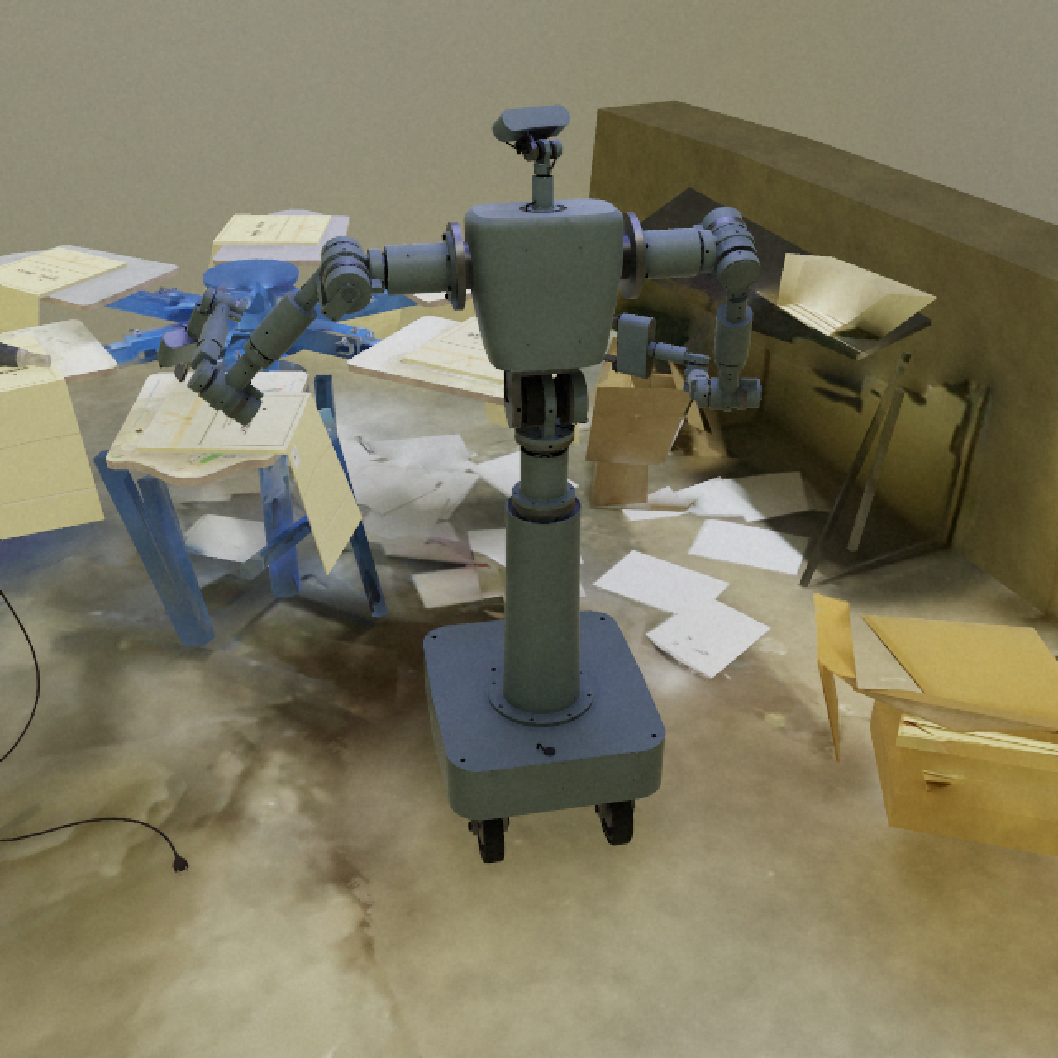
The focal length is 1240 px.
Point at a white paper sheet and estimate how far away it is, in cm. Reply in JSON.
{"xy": [710, 632], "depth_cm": 370.6}
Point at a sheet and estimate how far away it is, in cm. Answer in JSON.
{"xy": [387, 498], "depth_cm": 440.5}
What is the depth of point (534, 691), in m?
2.782
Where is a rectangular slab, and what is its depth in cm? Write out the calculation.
Position in the image: (185, 432)
Edge pixels: (176, 391), (360, 511)
Apparent span = √((360 - 176)² + (511 - 391)²) = 220 px
Actual span ≈ 52.3 cm
Depth = focal length · actual span / apparent span = 1240 · 52.3 / 220 = 294.8 cm
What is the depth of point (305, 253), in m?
3.865
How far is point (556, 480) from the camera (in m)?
2.560
